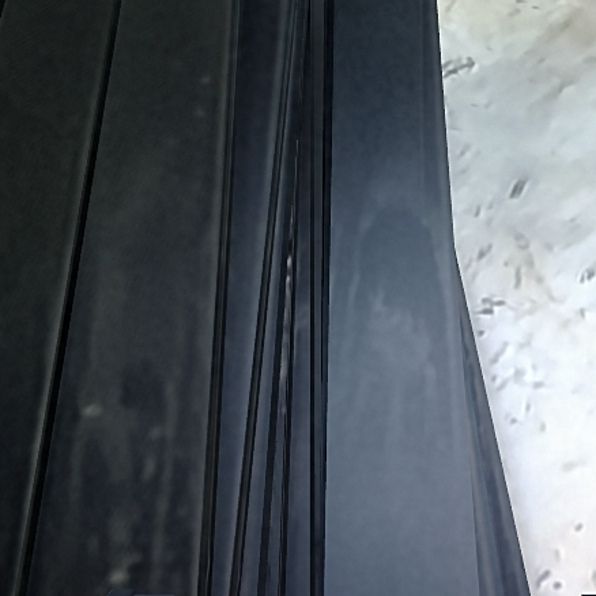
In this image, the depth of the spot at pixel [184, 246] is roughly 230 mm.
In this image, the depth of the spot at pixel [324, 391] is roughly 268 mm.
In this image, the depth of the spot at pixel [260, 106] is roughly 262 mm.
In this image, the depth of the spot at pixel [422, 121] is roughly 266 mm.
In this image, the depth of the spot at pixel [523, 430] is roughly 339 mm.
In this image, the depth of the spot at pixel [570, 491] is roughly 327 mm.
